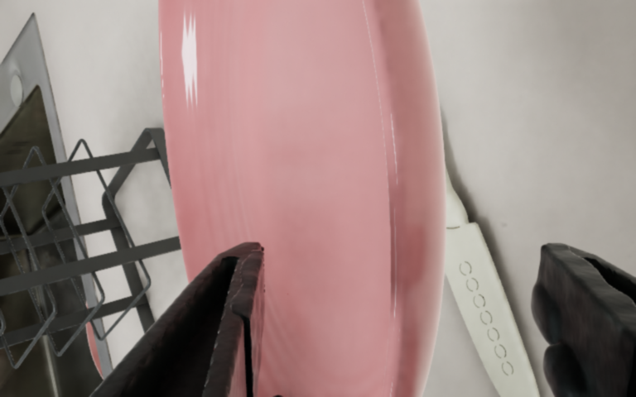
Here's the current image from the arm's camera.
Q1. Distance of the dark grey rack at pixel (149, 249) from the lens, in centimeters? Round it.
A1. around 53cm

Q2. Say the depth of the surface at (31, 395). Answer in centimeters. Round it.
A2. around 134cm

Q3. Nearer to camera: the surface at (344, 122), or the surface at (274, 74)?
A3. the surface at (344, 122)

